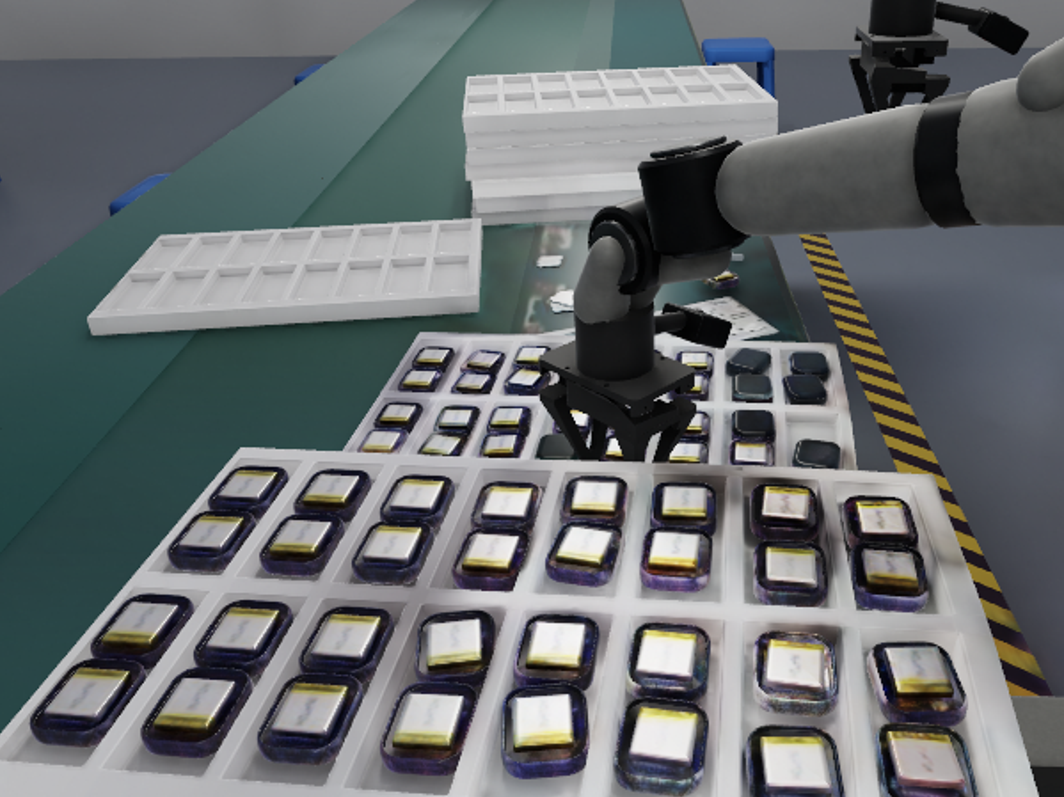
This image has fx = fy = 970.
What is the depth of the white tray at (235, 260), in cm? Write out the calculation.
Real size ≈ 45.9 cm
Edge pixels: (115, 286), (481, 264)
Apparent size = √((481 − 115)² + (286 − 264)²) = 367 px
Depth = focal length × real size ÷ apparent size = 970 × 45.9 ÷ 367 = 121.3 cm
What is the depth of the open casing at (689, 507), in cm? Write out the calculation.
Real size ≈ 3.9 cm
Edge pixels: (652, 505), (717, 510)
Apparent size = √((717 − 652)² + (510 − 505)²) = 65 px
Depth = focal length × real size ÷ apparent size = 970 × 3.9 ÷ 65 = 58.2 cm
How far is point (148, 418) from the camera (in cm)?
95.9
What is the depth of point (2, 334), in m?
1.136
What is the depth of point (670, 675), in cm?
45.8
